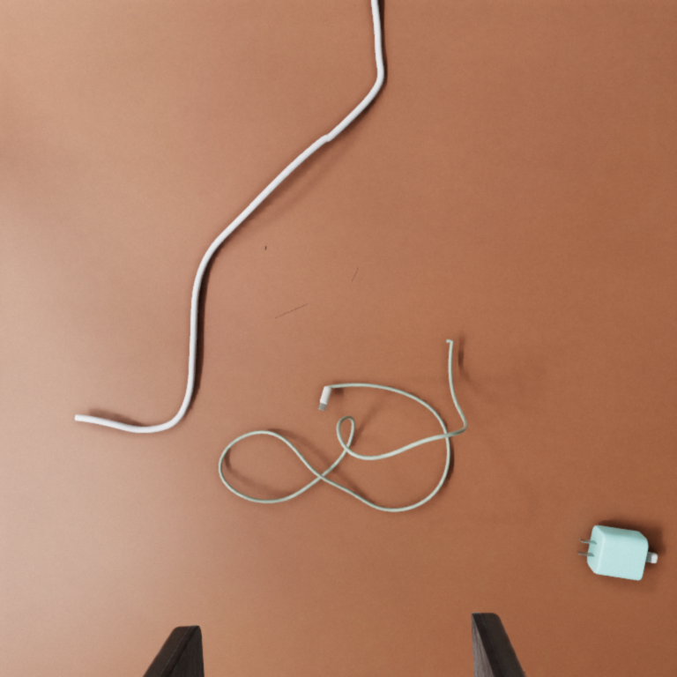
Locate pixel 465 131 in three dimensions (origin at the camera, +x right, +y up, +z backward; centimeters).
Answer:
(11.9, 19.3, -56.9)

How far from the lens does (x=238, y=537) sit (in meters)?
0.623

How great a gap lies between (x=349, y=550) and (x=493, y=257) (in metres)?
0.324

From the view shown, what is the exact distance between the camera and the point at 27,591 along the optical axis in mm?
642

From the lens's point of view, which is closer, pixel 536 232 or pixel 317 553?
pixel 536 232

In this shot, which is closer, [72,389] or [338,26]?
[338,26]

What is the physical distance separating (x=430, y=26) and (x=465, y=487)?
17.27 inches

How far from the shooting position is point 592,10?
1.809 feet

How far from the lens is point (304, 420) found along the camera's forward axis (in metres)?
0.606

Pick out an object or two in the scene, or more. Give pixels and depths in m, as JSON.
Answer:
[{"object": "light teal phone charger", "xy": [609, 546], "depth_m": 0.574}, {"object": "white charger cable", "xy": [446, 435], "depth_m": 0.481}, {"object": "power strip cord", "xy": [190, 387], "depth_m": 0.600}]

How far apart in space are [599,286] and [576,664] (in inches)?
15.03

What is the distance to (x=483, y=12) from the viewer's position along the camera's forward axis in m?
0.556

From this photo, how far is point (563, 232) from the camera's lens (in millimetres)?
574

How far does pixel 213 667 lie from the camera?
25.20 inches

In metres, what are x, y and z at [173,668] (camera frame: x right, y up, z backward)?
(-0.034, -0.069, -0.127)

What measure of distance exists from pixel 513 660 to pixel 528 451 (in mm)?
503

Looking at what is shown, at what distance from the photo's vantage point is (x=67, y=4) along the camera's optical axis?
1.886ft
